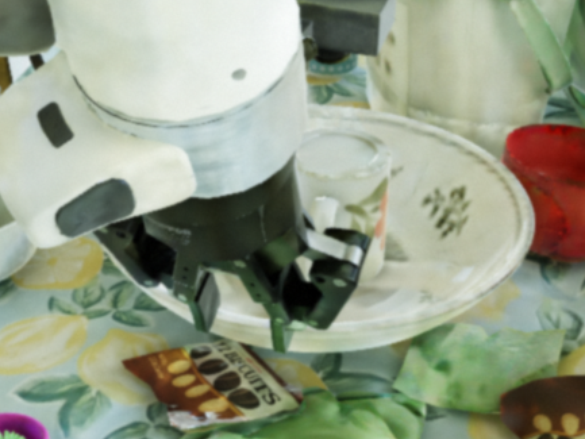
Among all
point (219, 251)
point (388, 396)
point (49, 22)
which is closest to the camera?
point (49, 22)

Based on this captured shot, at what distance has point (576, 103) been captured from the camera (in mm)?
1092

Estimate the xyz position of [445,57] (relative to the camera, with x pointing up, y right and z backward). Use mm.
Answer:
(140, 132, -915)

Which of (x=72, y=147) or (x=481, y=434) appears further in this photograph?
(x=481, y=434)

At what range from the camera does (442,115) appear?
0.948 metres

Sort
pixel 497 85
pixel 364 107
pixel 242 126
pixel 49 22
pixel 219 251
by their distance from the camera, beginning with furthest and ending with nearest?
1. pixel 364 107
2. pixel 497 85
3. pixel 219 251
4. pixel 242 126
5. pixel 49 22

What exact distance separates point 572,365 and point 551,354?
22mm

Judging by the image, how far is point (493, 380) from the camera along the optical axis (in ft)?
2.320

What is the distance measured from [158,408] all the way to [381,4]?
0.352m

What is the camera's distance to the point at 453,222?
34.13 inches

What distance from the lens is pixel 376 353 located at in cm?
76.0

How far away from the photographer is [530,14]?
863mm

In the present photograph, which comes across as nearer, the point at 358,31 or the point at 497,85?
the point at 358,31

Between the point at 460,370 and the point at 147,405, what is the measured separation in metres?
0.213

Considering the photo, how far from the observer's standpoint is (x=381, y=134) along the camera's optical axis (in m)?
0.932

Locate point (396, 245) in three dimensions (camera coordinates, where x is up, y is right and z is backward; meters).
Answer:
(-0.021, 0.085, -0.863)

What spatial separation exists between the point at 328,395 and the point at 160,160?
0.349 metres

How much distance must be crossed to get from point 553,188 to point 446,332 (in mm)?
157

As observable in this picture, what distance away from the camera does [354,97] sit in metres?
1.136

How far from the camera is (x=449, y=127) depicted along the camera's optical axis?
3.130 feet

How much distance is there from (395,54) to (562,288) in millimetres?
269

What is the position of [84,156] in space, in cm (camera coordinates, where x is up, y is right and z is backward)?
(2.3, -7.7, -38.8)
